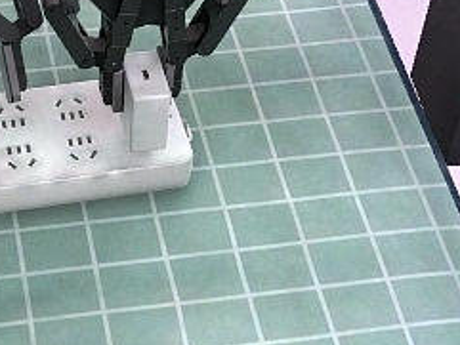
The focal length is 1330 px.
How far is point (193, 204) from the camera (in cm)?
91.3
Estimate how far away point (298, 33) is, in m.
1.029
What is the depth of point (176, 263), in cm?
87.9
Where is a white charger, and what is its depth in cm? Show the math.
Pixel: (144, 136)
Edge pixels: (141, 152), (149, 51)
Apparent size = sqrt((149 - 141)^2 + (152 - 51)^2) = 101 px
Physical size: about 6.6 cm
Distance = focal length * physical size / apparent size = 1330 * 6.6 / 101 = 86.9 cm
